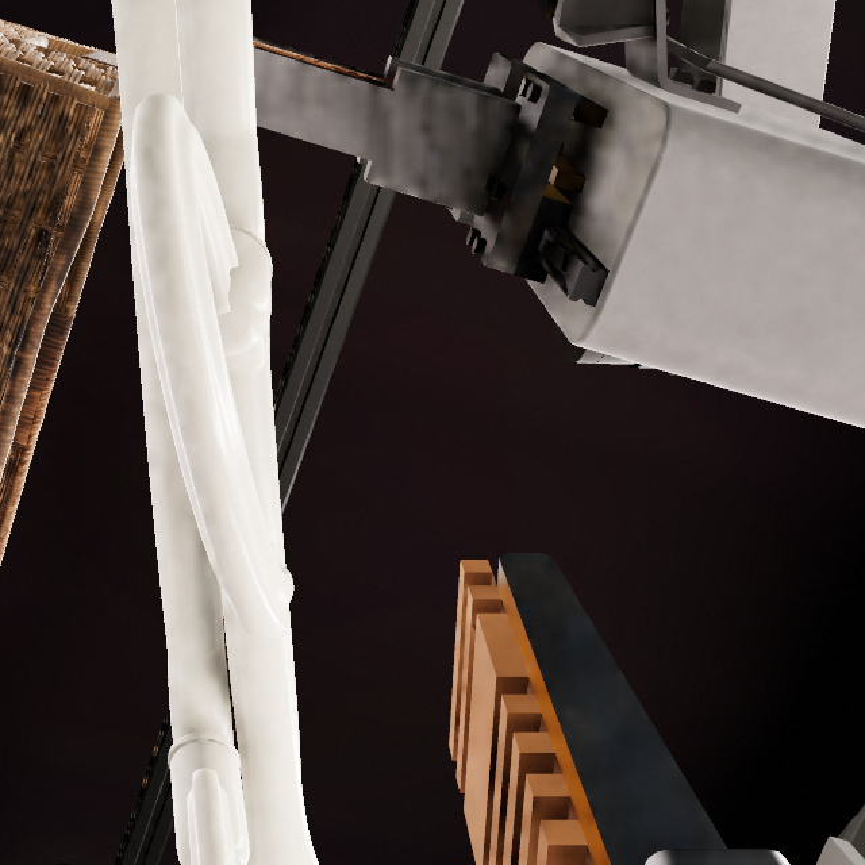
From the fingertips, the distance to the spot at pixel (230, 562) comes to 3 centimeters.
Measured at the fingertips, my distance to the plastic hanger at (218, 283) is 8 centimeters.
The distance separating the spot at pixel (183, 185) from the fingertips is 5 centimeters.
